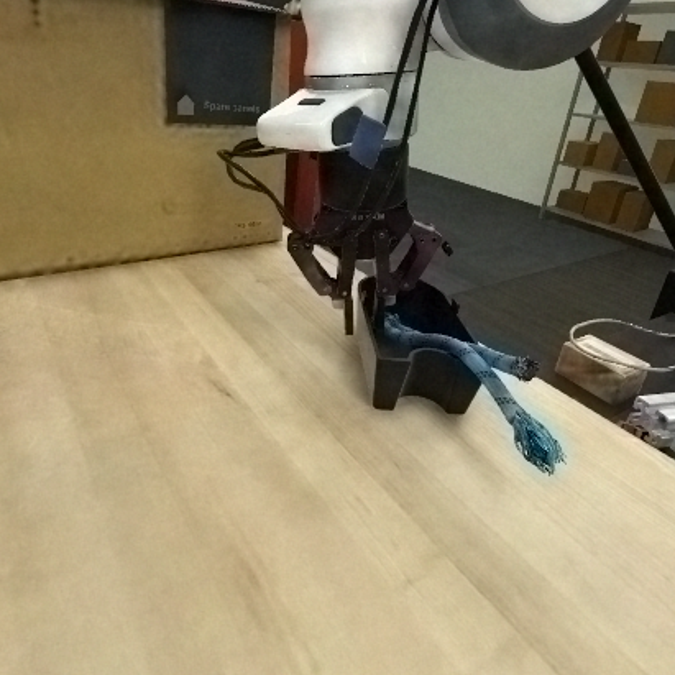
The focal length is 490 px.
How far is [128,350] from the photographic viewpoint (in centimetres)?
46.1

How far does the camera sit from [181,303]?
1.806 feet

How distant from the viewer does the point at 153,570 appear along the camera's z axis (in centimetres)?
29.8

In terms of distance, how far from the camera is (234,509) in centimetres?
33.9

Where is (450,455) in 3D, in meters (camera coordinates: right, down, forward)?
(0.080, 0.073, 0.413)

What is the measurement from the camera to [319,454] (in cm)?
39.1

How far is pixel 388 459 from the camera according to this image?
0.399 metres

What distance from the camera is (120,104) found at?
19.86 inches

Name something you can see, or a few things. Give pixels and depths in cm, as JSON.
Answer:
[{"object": "small carton", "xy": [615, 378], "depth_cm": 73.5}, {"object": "blue rope", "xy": [534, 429], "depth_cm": 35.0}]

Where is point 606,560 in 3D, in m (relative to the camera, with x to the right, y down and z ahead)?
(0.162, 0.123, 0.357)

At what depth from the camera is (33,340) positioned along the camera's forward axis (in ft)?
1.480
